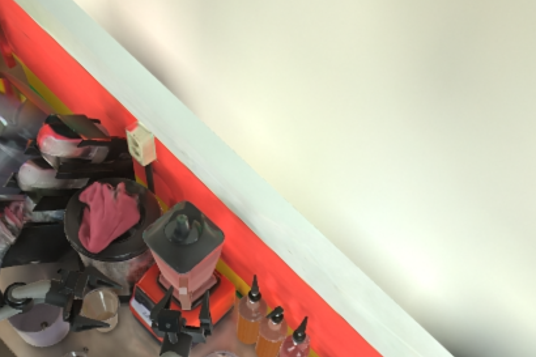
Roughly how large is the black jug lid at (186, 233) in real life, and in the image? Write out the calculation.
Actual size ≈ 13.2 cm
Endpoints: (161, 258), (205, 215)
Apparent size = √((205 - 161)² + (258 - 215)²) = 62 px
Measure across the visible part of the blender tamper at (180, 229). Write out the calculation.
Actual size ≈ 7.5 cm
Endpoints: (166, 224), (199, 236)
Apparent size = √((199 - 166)² + (236 - 224)²) = 35 px
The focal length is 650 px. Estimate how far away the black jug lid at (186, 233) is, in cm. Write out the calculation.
Depth = focal length · actual size / apparent size = 650 · 13.2 / 62 = 138.4 cm
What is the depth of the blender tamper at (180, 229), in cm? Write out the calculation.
Depth = focal length · actual size / apparent size = 650 · 7.5 / 35 = 139.3 cm
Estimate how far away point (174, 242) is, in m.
1.36
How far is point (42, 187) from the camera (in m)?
1.56
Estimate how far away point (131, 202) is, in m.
1.53
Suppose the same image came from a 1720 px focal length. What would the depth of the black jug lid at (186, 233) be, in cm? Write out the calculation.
Depth = focal length · actual size / apparent size = 1720 · 13.2 / 62 = 366.2 cm
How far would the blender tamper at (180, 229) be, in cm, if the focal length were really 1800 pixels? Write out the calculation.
Depth = focal length · actual size / apparent size = 1800 · 7.5 / 35 = 385.7 cm
